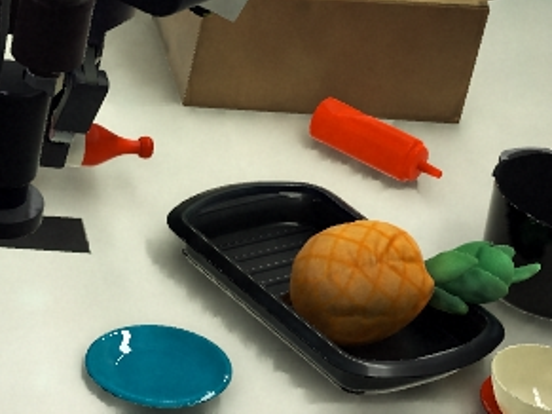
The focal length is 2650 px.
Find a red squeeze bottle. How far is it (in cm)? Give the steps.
Location: (414, 156)
Edge pixels: (314, 112), (441, 176)
Size in the image = √((441 - 314)² + (176 - 112)²) = 142 px
Physical size ≈ 11.3 cm
Distance = focal length · physical size / size in the image = 2650 · 11.3 / 142 = 210.9 cm
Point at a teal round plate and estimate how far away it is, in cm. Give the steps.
Location: (120, 371)
Edge pixels: (85, 366), (231, 366)
Size in the image = 231 - 85 = 146 px
Physical size ≈ 9.9 cm
Distance = focal length · physical size / size in the image = 2650 · 9.9 / 146 = 179.7 cm
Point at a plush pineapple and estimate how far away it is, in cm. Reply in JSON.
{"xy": [363, 282], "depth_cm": 182.7}
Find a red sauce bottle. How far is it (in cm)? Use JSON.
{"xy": [99, 152], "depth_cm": 199.8}
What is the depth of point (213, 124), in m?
2.134
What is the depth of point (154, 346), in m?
1.822
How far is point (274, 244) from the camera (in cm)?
197.2
